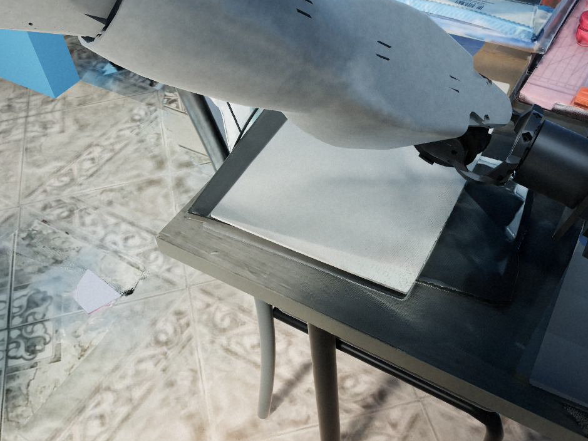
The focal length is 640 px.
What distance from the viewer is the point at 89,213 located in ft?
5.810

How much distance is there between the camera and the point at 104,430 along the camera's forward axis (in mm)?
1325

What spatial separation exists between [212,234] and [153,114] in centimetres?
149.1

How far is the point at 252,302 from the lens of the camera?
152.1 cm

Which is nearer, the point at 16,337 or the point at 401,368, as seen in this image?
the point at 401,368

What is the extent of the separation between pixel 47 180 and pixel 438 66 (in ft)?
5.370

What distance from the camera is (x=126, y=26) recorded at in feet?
1.118

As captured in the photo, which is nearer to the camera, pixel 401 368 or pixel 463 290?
pixel 463 290

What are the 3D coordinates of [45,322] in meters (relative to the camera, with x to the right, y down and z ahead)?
(-0.598, 0.245, 1.527)

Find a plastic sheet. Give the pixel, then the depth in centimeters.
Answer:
[552, 390], 50.8 centimeters

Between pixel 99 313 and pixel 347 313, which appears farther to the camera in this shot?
pixel 99 313

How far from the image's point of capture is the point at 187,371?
1.407 metres

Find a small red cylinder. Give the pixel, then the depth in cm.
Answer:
[585, 34], 80.0 cm

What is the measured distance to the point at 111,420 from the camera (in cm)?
134.1

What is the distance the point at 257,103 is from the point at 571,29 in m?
0.595

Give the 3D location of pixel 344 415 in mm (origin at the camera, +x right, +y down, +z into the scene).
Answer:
(104, 400, 1309)

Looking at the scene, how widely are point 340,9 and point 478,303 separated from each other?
11.72 inches

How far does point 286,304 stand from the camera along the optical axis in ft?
1.977

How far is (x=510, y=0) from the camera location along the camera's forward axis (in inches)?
31.58
